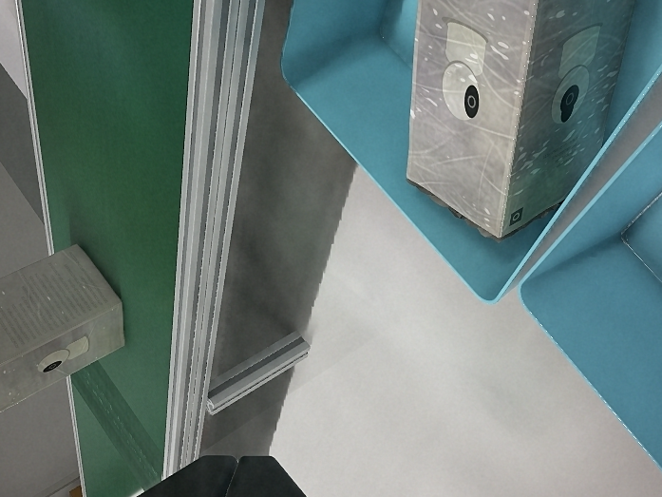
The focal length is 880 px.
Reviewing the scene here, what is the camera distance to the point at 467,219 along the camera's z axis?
0.55 meters

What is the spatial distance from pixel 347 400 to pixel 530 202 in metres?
0.55

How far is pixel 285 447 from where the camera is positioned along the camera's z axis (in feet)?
4.14

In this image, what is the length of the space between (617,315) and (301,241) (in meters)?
0.45

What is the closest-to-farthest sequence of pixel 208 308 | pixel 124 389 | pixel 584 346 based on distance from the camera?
pixel 584 346, pixel 208 308, pixel 124 389

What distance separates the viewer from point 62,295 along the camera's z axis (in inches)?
36.55

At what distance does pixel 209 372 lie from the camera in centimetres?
93.3

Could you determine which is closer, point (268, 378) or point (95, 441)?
point (268, 378)

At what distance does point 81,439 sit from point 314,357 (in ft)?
2.18

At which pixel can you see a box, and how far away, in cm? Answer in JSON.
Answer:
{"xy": [28, 348], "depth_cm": 88.5}

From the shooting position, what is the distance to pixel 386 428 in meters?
0.98

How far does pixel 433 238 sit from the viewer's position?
1.943 feet

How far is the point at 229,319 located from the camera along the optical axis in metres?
1.22

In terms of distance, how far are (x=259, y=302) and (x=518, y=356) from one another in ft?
1.49

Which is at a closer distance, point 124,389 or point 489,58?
point 489,58

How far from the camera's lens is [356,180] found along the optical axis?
0.81 m

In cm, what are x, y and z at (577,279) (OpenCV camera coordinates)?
(15.6, 2.0, 55.7)

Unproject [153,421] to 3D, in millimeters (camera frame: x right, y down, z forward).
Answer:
(-214, 209, 1059)
